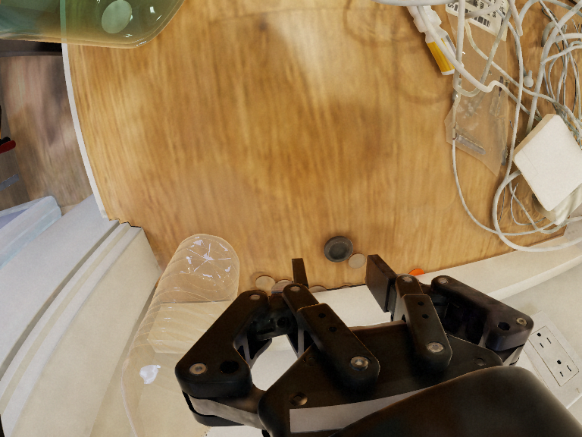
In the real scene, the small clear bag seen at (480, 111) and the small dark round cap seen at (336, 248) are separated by 18.3cm, point to point.
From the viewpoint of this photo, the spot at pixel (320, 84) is 18.0cm away.
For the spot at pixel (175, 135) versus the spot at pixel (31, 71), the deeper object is the spot at pixel (31, 71).
